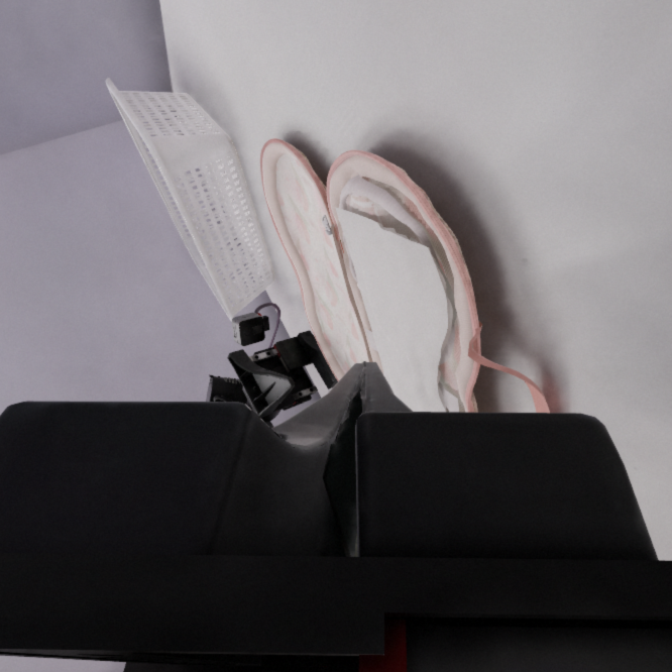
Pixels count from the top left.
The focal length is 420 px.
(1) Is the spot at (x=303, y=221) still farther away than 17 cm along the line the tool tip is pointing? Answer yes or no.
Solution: yes
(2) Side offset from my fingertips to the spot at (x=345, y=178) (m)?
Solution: left 0.019 m
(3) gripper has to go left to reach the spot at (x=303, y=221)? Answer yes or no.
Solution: yes
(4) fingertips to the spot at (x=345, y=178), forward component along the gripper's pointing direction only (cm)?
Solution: ~18.5 cm
